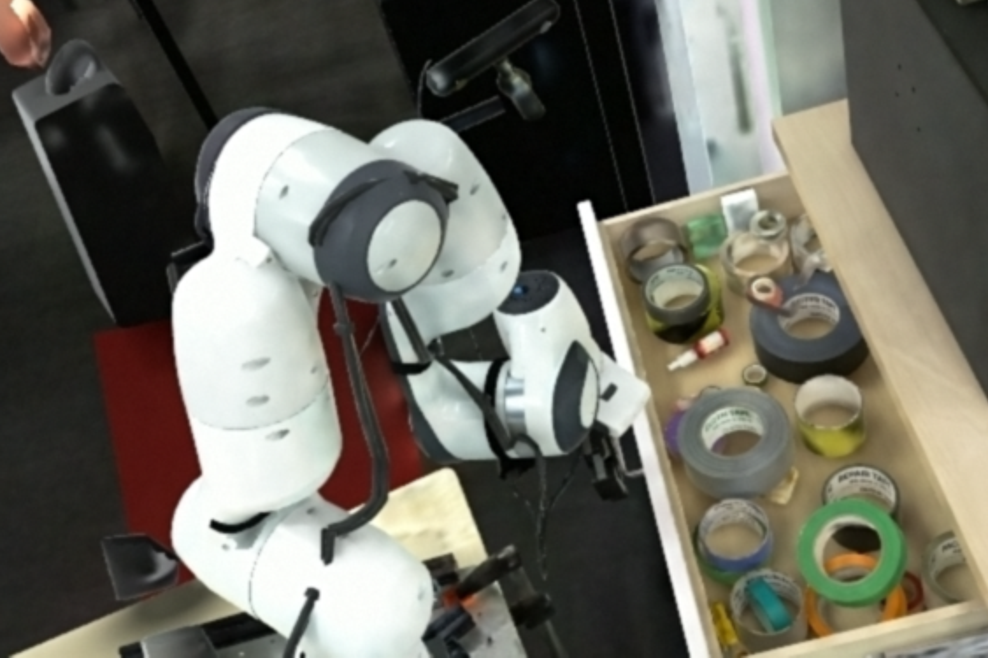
the green tape roll seen at [883, 571] range from camera (m) = 1.36
required jaw opening for the green tape roll seen at [883, 571] (m) = 0.12
